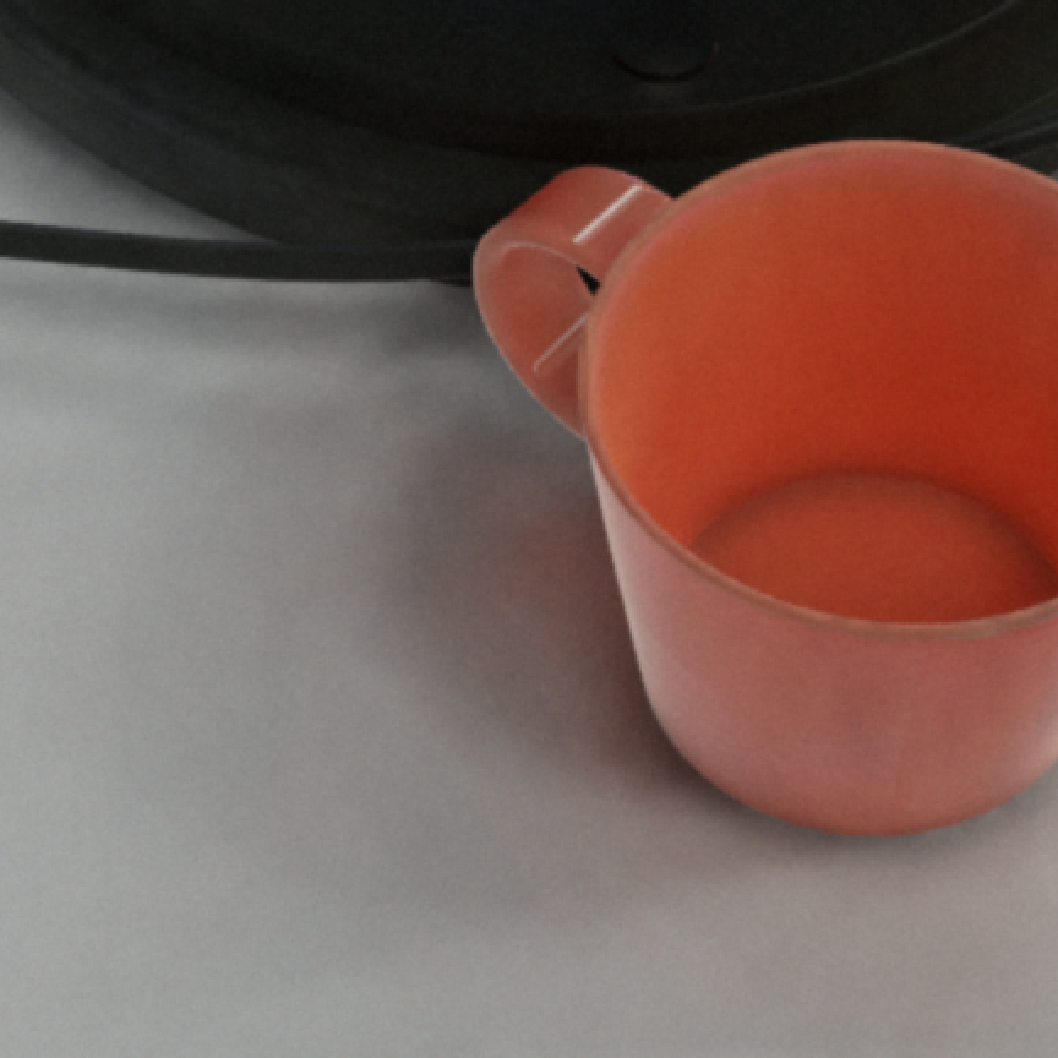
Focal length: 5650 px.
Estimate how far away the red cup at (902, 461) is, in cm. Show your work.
Actual size ≈ 6.4 cm
Edge pixels: (769, 154), (1038, 776)
Size in pixels = √((1038 - 769)² + (776 - 154)²) = 678 px
Distance = focal length · actual size / size in pixels = 5650 · 6.4 / 678 = 53.3 cm
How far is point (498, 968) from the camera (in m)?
0.524
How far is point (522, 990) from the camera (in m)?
0.523
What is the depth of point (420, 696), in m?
0.542
